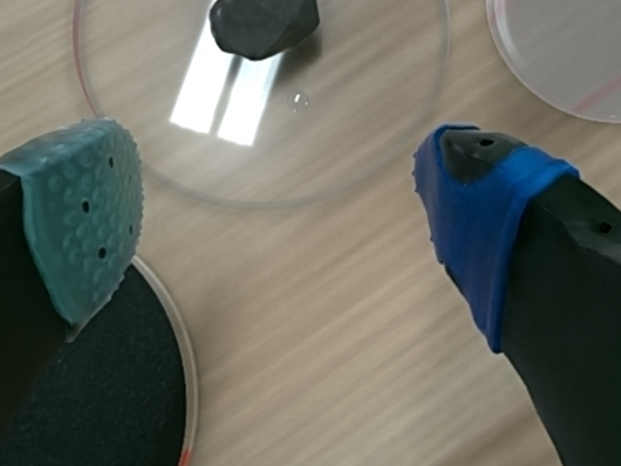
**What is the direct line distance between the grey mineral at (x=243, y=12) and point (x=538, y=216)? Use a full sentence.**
Point (x=538, y=216) lies at a distance from the grey mineral at (x=243, y=12) of about 9.9 cm.

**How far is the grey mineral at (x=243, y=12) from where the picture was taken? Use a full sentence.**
Along the camera's viewing axis, the grey mineral at (x=243, y=12) is 16.1 cm out.

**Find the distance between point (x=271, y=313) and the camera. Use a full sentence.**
The estimated depth of point (x=271, y=313) from the camera is 17.0 cm.

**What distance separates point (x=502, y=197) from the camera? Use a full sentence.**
Point (x=502, y=197) has a depth from the camera of 9.2 cm.

